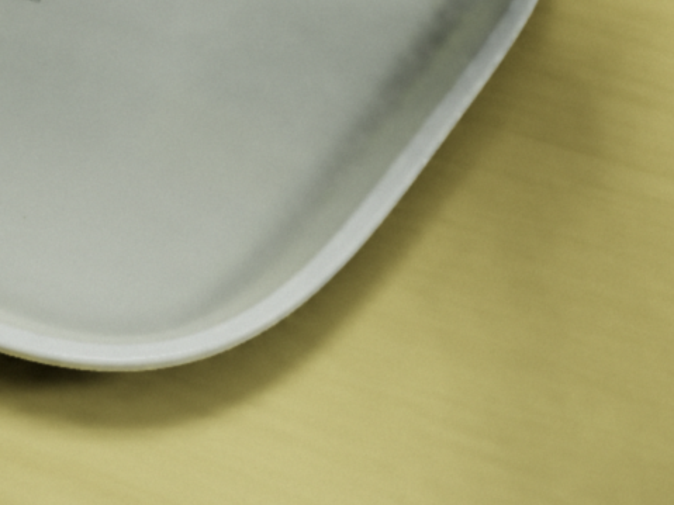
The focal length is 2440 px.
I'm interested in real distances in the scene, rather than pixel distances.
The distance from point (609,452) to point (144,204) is 8 cm.
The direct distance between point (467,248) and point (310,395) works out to 4 cm.
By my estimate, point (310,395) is 36 cm from the camera.
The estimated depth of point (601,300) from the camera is 38 cm.
